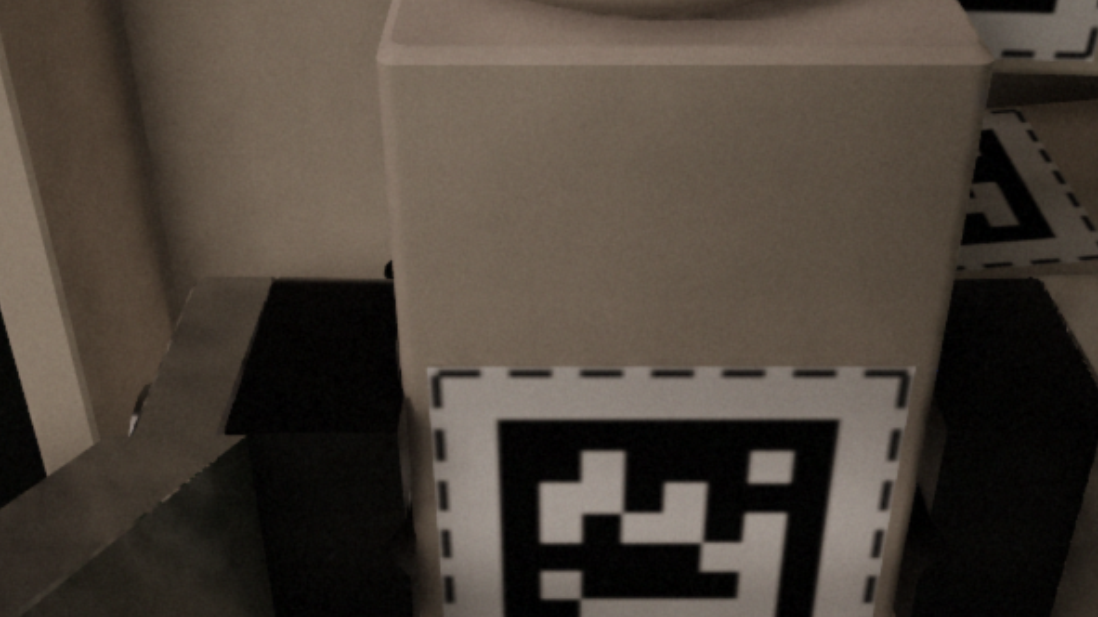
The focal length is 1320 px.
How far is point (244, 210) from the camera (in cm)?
14.0
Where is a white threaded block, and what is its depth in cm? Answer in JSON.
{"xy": [684, 287], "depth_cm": 7.0}
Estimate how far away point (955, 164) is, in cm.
6.6
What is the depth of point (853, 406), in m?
0.074
